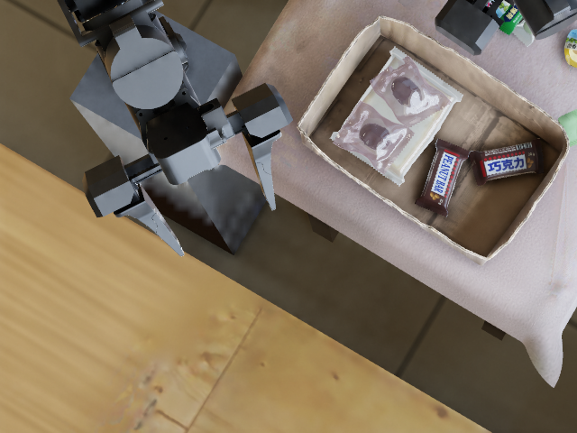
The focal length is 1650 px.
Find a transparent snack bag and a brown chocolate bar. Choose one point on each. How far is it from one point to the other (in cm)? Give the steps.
Transparent snack bag: at (398, 85), depth: about 182.2 cm
Brown chocolate bar: at (443, 187), depth: about 184.1 cm
Offset in the image plane: about 12.3 cm
Depth offset = 184.1 - 182.2 = 1.9 cm
Distance = sqrt(offset in the image plane^2 + depth offset^2) = sqrt(12.3^2 + 1.9^2) = 12.4 cm
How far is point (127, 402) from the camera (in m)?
2.091
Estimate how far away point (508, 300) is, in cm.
184.4
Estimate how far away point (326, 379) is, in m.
2.088
